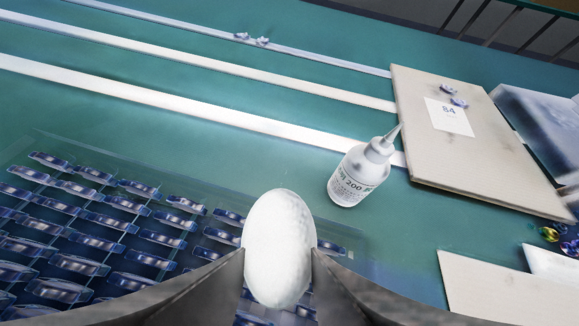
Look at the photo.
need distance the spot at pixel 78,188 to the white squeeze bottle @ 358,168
31.2 centimeters
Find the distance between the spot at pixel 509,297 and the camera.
23.1 centimeters
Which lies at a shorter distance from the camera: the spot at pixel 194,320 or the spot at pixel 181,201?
the spot at pixel 194,320
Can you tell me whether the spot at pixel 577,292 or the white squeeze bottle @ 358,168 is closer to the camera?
the white squeeze bottle @ 358,168
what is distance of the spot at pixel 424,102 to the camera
45.0 centimeters
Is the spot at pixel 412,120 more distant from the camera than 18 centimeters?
yes
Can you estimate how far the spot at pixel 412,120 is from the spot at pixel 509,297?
31.0 centimeters
